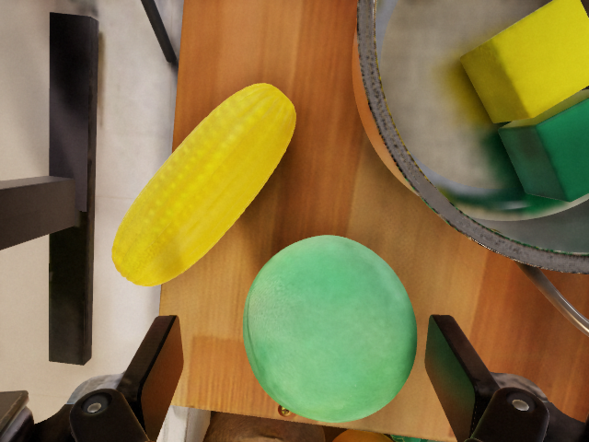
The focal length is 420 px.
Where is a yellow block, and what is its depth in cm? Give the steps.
Location: (505, 74)
Endpoints: (514, 23), (560, 101)
Span in pixels = √((560 − 514)² + (101 − 23)²) = 91 px
Real span ≈ 2.9 cm
Depth = focal length × real span / span in pixels = 420 × 2.9 / 91 = 13.4 cm
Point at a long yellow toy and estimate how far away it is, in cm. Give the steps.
Location: (187, 223)
Endpoints: (127, 279), (282, 92)
Span in pixels = √((282 − 127)² + (279 − 92)²) = 243 px
Real span ≈ 8.7 cm
Depth = focal length × real span / span in pixels = 420 × 8.7 / 243 = 15.0 cm
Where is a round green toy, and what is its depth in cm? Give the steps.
Location: (359, 331)
Endpoints: (299, 241), (358, 418)
Span in pixels = √((358 − 299)² + (418 − 241)²) = 187 px
Real span ≈ 5.9 cm
Depth = focal length × real span / span in pixels = 420 × 5.9 / 187 = 13.3 cm
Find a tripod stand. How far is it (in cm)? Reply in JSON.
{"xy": [154, 18], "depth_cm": 63.7}
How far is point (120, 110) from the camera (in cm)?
73.5
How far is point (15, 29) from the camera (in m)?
0.717
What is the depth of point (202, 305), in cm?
18.5
